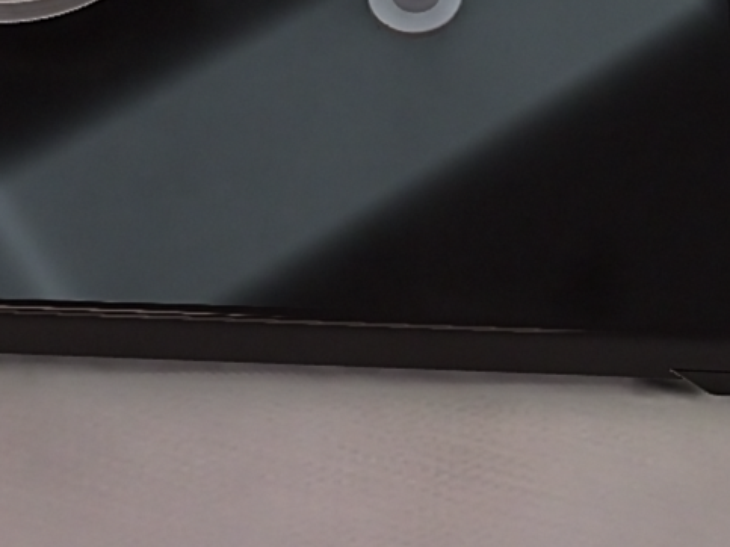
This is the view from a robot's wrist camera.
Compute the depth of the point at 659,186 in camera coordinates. 24.2 cm or so.
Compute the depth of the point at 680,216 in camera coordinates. 23.9 cm or so.
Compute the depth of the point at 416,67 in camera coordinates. 25.4 cm or so.
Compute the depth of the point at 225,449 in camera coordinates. 23.9 cm or so.
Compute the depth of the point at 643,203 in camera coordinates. 24.1 cm or so.
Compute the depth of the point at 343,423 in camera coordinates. 24.0 cm or so.
